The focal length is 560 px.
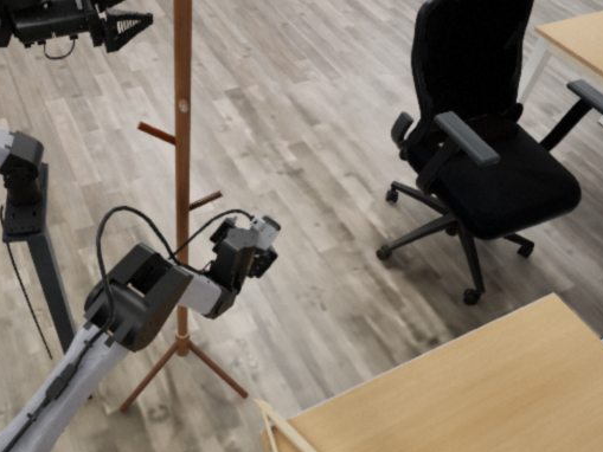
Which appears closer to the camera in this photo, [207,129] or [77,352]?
[77,352]

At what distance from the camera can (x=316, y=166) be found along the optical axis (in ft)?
8.925

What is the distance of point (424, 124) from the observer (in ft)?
6.891

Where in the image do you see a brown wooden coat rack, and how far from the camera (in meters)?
(180,17), 0.936 meters

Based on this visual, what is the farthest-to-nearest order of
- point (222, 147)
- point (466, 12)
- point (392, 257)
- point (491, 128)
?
1. point (222, 147)
2. point (392, 257)
3. point (491, 128)
4. point (466, 12)

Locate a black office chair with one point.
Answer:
[460,60]

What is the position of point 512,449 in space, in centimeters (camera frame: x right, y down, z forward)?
(40.6, 43.3, 115.6)

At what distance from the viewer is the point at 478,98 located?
223.0 cm

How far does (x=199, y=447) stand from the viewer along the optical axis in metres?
1.776

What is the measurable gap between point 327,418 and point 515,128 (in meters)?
1.557

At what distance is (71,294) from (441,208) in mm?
1534

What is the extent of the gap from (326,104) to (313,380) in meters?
1.604

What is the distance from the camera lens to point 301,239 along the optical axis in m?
2.404

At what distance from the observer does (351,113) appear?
3036mm

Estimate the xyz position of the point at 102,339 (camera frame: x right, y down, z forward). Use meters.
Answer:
(-0.257, 0.146, 0.706)

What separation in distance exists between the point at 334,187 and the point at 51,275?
1577 millimetres

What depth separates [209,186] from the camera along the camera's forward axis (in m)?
2.525

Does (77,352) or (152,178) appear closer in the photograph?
(77,352)

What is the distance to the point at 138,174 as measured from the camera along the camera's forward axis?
2.506 meters
